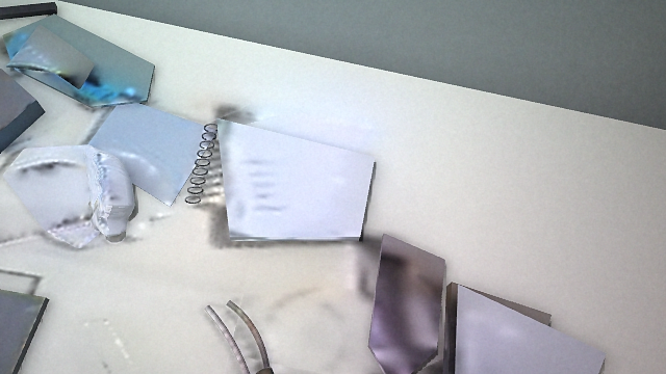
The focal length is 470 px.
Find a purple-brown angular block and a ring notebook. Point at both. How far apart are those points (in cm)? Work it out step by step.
Purple-brown angular block: pixel (394, 330), depth ≈ 46.7 cm
Ring notebook: pixel (304, 208), depth ≈ 51.5 cm
Difference across the image ≈ 15.2 cm
Depth difference = 51.5 - 46.7 = 4.8 cm
Total distance = sqrt(difference across the image^2 + depth difference^2) = sqrt(15.2^2 + 4.8^2) = 15.9 cm
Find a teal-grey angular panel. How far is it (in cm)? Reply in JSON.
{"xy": [127, 76], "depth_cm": 58.1}
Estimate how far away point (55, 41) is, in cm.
59.3
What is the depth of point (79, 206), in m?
0.500
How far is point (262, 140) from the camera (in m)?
0.550
